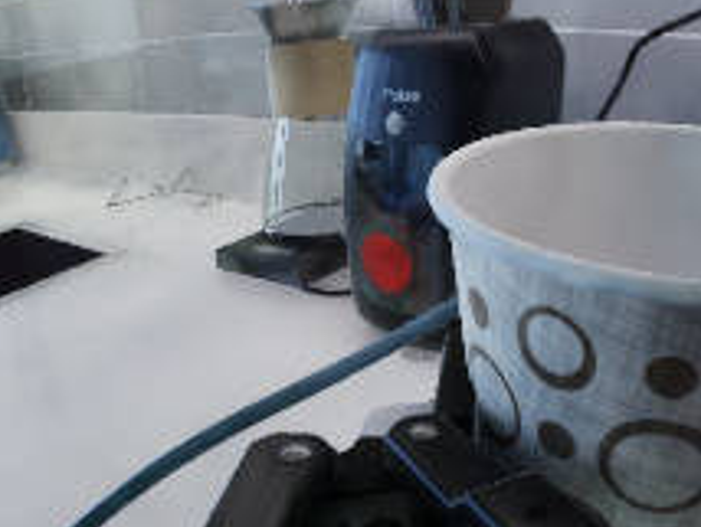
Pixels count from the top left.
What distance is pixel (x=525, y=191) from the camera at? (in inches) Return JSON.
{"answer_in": 6.3}
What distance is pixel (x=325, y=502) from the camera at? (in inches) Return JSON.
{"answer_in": 4.4}
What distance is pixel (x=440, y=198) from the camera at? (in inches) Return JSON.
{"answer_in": 4.7}
